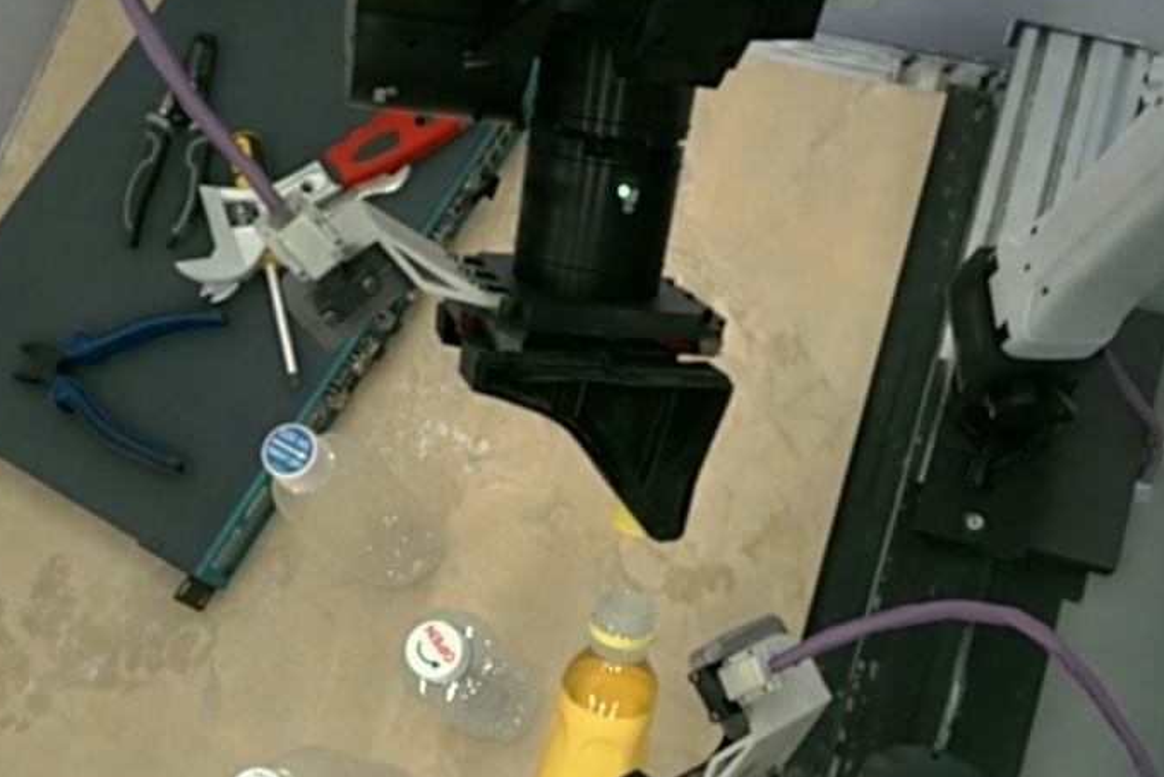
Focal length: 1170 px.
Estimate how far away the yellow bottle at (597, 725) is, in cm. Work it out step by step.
Physical span: about 4.6 cm
Endpoints: (553, 713), (649, 739)
Span in pixels = sqrt((649 - 553)^2 + (739 - 713)^2) = 99 px
Depth = focal length * physical span / span in pixels = 1170 * 4.6 / 99 = 54.4 cm
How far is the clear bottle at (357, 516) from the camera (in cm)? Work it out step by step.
Physical span: about 5.9 cm
Endpoints: (327, 547), (397, 477)
Span in pixels = sqrt((397 - 327)^2 + (547 - 477)^2) = 99 px
Depth = focal length * physical span / span in pixels = 1170 * 5.9 / 99 = 69.7 cm
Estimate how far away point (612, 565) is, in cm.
78.7
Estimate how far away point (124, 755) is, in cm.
79.0
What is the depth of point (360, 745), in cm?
77.5
